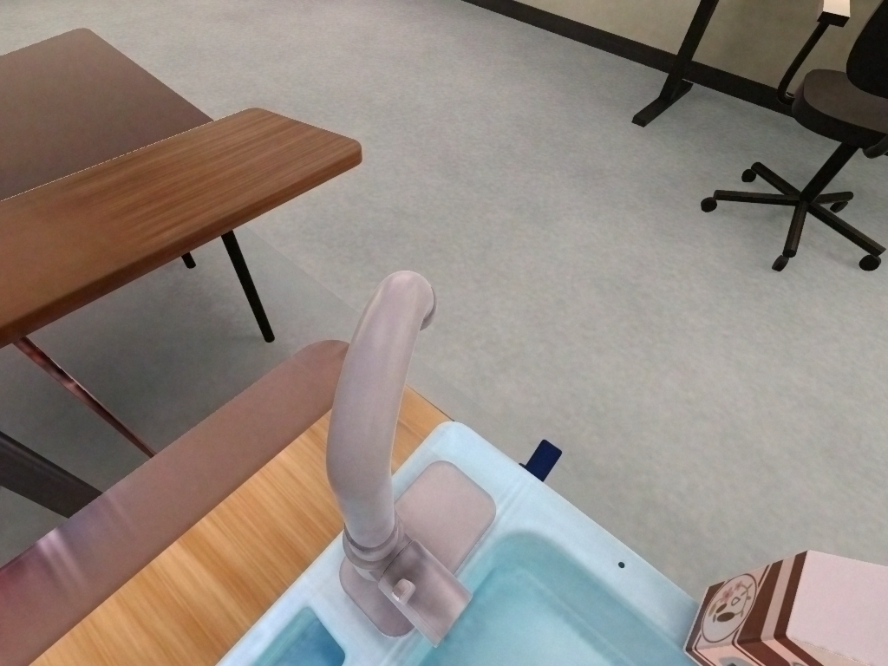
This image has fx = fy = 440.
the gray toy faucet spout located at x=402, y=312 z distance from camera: 132 mm
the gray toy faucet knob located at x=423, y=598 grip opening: 34 mm
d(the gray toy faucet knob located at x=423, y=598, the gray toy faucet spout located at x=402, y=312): 125 mm
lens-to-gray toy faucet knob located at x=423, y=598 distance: 180 mm
